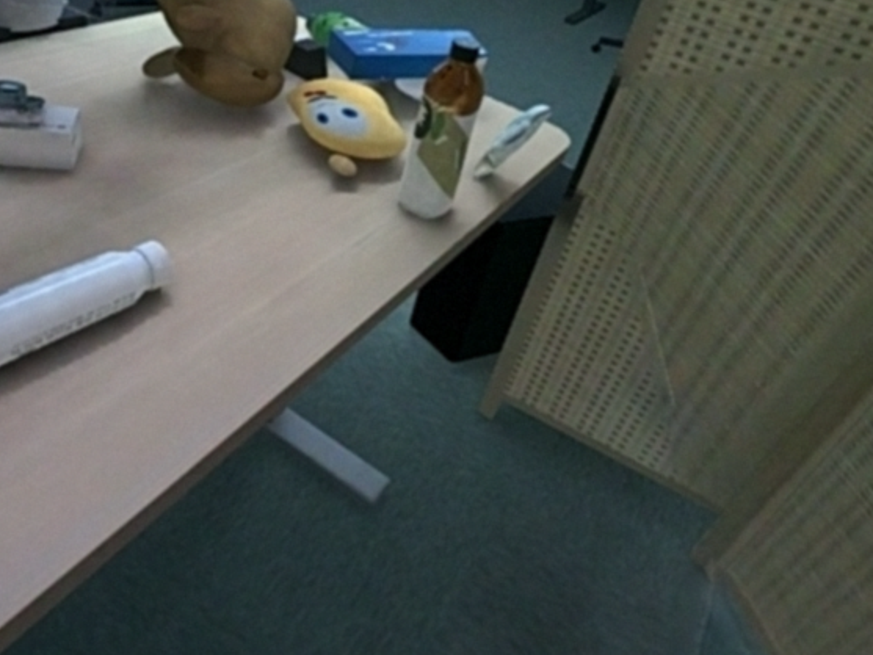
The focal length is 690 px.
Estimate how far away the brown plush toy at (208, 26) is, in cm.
85.4
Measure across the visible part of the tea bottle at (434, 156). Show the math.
Real size ≈ 17.8 cm
Endpoints: (418, 214), (461, 62)
Size in pixels = √((461 − 418)² + (214 − 62)²) = 158 px
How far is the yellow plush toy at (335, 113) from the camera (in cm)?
90.0
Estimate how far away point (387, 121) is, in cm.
85.1
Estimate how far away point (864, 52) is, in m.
0.897
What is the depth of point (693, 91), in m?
1.045
